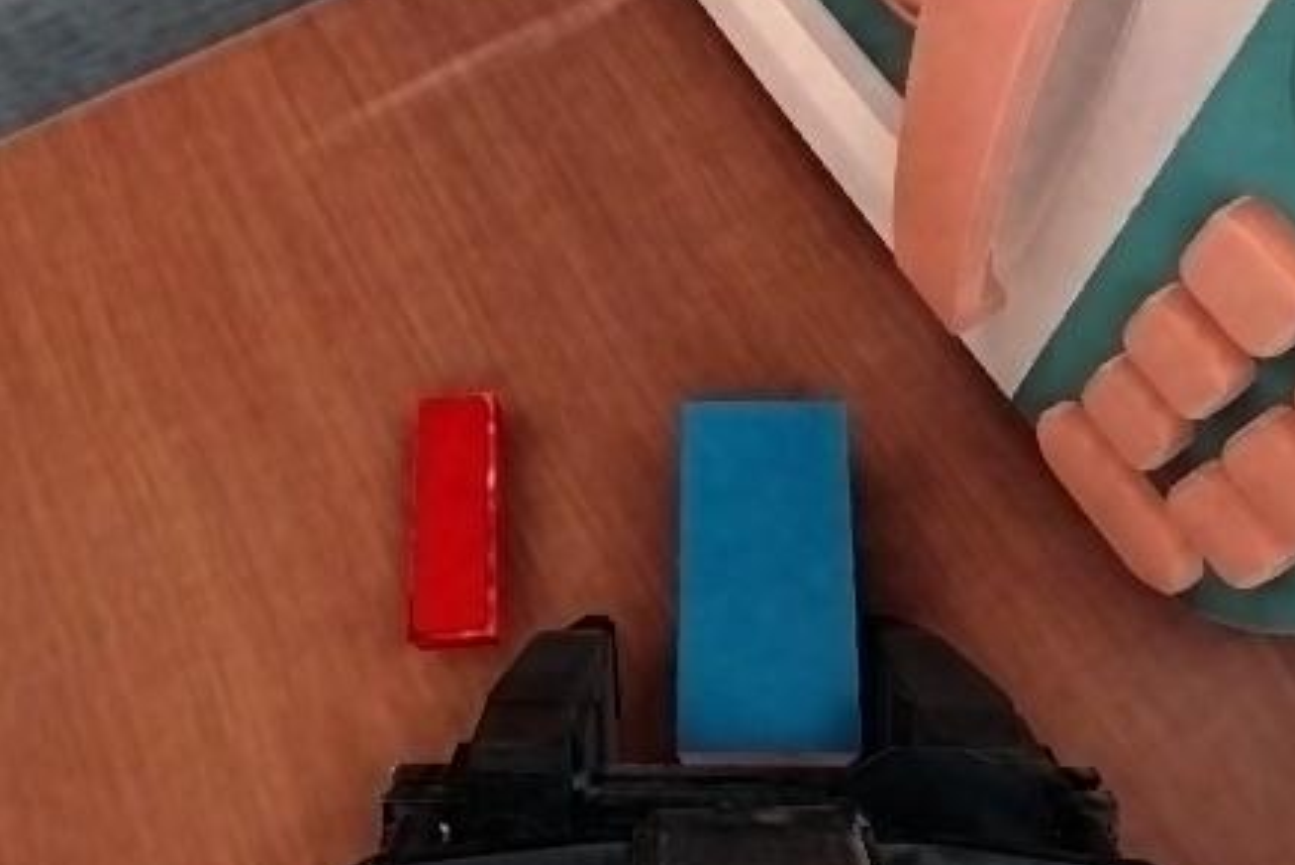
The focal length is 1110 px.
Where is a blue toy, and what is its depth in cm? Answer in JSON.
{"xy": [752, 459], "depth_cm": 19.2}
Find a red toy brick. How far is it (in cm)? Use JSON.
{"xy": [458, 530], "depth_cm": 20.6}
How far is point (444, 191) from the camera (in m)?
0.25
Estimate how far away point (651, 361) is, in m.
0.23
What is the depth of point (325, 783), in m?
0.20
